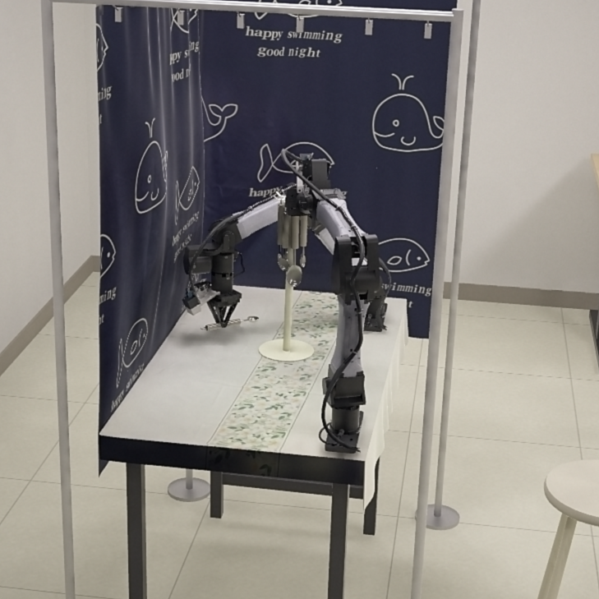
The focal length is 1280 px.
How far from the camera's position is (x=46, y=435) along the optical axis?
4.477 m

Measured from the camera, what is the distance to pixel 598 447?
14.827 ft

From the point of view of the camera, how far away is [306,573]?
3713mm

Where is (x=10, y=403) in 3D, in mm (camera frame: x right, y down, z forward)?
(-1064, 384, 4708)

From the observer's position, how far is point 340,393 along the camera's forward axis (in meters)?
2.859

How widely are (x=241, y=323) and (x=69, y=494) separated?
0.843 meters

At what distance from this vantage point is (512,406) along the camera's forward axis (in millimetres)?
4814

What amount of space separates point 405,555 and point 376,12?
1.945m

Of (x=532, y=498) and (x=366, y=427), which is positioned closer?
(x=366, y=427)

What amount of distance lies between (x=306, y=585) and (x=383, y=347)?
767 mm

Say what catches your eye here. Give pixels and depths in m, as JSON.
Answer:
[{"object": "white utensil rack", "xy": [270, 352], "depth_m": 3.329}, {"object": "steel scoop", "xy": [297, 274], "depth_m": 3.269}]

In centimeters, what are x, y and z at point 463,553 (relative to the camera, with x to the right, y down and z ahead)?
(49.0, 76.1, 384.2)

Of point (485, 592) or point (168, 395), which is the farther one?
point (485, 592)

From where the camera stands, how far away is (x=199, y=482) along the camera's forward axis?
4.173 metres

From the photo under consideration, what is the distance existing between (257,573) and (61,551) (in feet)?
1.937

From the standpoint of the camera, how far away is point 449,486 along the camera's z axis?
422.6 cm

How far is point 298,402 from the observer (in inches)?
120.47

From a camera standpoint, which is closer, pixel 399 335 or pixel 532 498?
pixel 399 335
